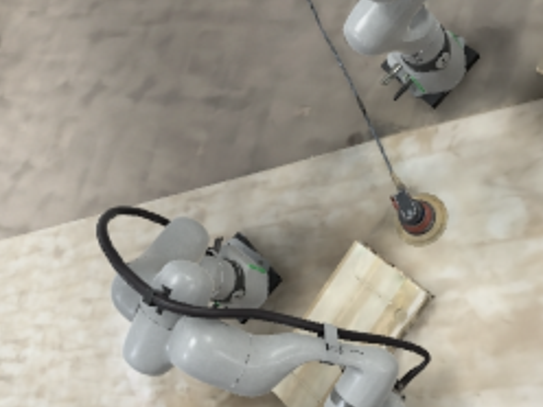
Query: Tell me the distance from the viewpoint to the point at (220, 272). [m] No need to be exact. Tell me briefly.
Result: Maybe 1.5 m.
Query: Tell me the distance from the viewpoint to the point at (423, 193). [m] No need to be exact. Tell me briefly.
Result: Maybe 1.5 m.
Query: Tell me the distance from the viewpoint to the point at (134, 298). [m] No need to be exact. Tell me briefly.
Result: Maybe 1.1 m.
Query: Tell me the distance from the viewpoint to the point at (331, 296). [m] No need to be exact. Tell me briefly.
Result: Maybe 1.5 m.
